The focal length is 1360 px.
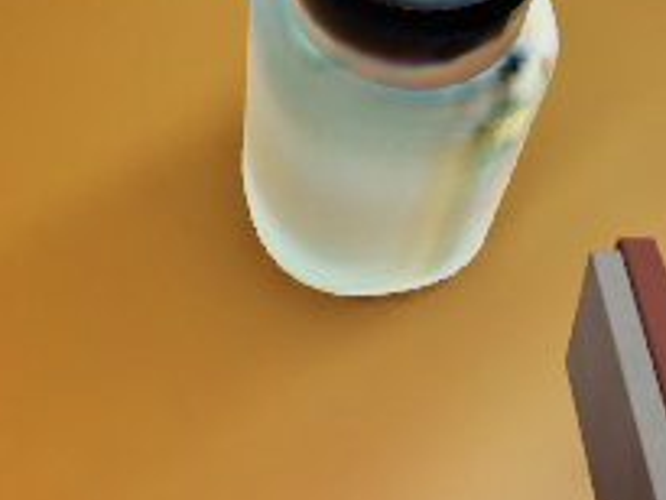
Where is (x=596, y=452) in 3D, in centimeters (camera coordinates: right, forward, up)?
(2.7, 14.1, -2.0)

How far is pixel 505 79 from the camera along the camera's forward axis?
0.25 metres

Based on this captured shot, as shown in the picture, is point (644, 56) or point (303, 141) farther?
point (644, 56)

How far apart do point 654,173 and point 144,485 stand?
0.481 feet

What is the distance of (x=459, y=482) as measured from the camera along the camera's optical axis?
30.4 centimetres

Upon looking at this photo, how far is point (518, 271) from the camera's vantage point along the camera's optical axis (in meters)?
0.33

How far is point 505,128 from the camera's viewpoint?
0.26 meters

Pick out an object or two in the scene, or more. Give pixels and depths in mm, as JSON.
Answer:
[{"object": "white bottle", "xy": [397, 89], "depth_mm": 251}]

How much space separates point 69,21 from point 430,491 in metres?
0.15

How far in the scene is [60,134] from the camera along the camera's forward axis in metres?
0.33

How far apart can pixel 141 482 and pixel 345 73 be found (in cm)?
10.5

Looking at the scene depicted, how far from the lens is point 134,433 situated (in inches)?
11.89

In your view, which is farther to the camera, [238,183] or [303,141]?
[238,183]

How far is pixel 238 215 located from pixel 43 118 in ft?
0.18

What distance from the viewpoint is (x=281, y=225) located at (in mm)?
301

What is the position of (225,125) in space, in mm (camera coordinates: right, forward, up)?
(-27, 338, 31)

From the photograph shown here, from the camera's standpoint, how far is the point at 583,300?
146 mm
